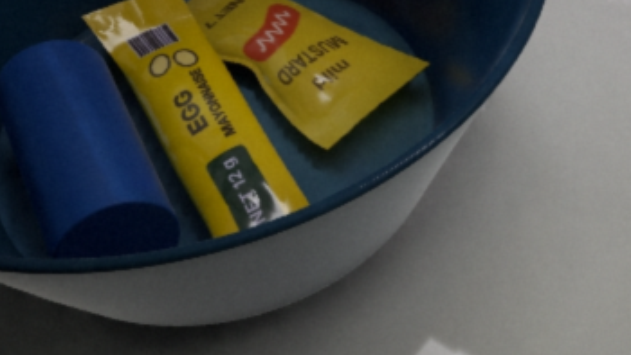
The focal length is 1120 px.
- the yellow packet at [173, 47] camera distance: 31.4 cm.
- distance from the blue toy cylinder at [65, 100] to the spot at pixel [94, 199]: 3.3 cm.
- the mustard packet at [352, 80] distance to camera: 29.8 cm.
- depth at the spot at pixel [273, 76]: 30.3 cm.
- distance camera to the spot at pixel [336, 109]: 29.3 cm.
